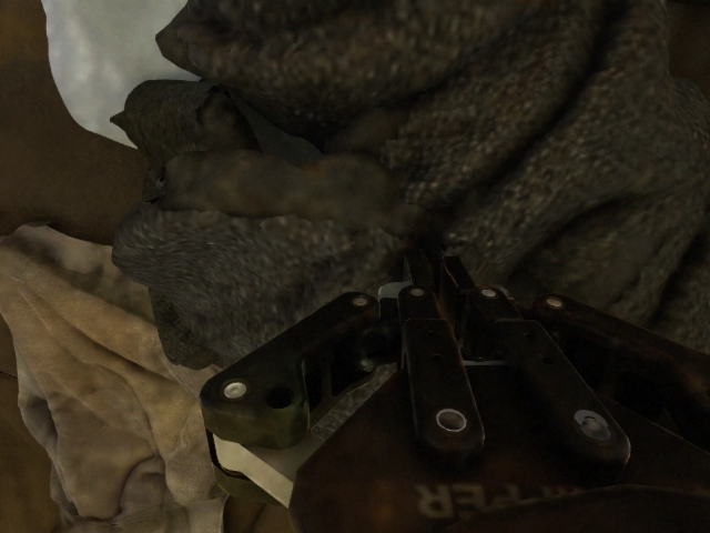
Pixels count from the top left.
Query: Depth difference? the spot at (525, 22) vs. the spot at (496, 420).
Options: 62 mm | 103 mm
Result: 62 mm
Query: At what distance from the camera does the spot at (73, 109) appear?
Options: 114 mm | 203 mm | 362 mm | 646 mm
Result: 362 mm
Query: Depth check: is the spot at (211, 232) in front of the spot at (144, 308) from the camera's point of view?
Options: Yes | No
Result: Yes
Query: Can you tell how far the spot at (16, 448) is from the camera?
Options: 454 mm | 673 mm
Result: 673 mm
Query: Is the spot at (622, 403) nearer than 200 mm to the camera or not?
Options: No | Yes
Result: Yes
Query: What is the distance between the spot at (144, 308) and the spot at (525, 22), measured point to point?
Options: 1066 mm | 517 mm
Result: 517 mm
